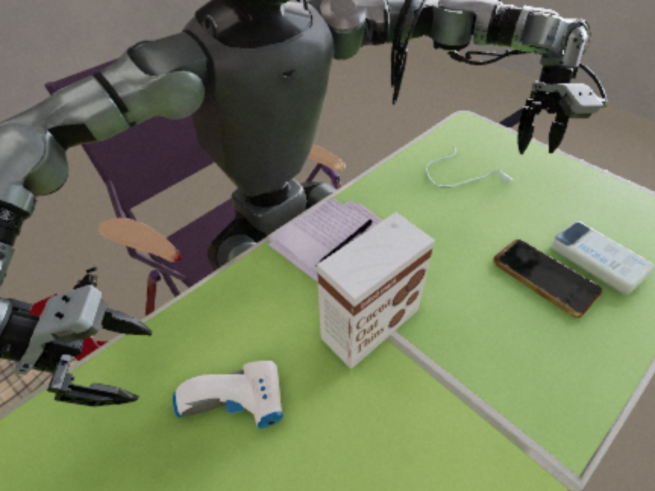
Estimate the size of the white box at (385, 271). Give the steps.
Real size: about 20.6 cm
Edge pixels: (320, 329), (427, 234)
Size in pixels = sqrt((427 - 320)^2 + (329 - 234)^2) = 143 px
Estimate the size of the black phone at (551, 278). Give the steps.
Real size: about 16.2 cm
Edge pixels: (504, 248), (591, 304)
Size in pixels = sqrt((591 - 504)^2 + (304 - 248)^2) = 103 px
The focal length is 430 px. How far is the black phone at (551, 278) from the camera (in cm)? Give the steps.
Distance from the camera = focal length * real size / size in pixels = 430 * 16.2 / 103 = 67.6 cm
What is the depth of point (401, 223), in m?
0.570
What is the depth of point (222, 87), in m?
0.557
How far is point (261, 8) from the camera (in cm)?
55.1
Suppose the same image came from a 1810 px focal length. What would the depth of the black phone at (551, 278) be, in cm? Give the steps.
Distance from the camera = focal length * real size / size in pixels = 1810 * 16.2 / 103 = 284.7 cm
